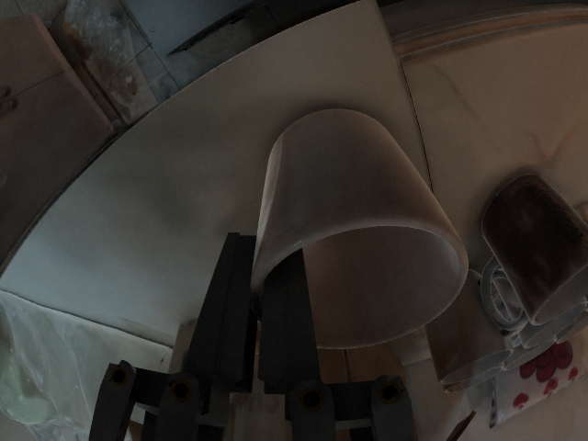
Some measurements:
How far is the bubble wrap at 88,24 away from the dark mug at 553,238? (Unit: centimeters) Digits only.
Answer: 122.7
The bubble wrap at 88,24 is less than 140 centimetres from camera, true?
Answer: Yes.
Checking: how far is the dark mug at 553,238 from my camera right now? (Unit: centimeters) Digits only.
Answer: 12.1
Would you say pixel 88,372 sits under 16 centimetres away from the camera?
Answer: No.
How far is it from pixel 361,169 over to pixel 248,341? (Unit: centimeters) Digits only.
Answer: 7.0
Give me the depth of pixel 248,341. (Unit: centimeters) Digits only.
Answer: 8.8
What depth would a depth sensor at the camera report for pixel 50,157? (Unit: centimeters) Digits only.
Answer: 53.2
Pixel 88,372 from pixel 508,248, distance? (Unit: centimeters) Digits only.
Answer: 49.8
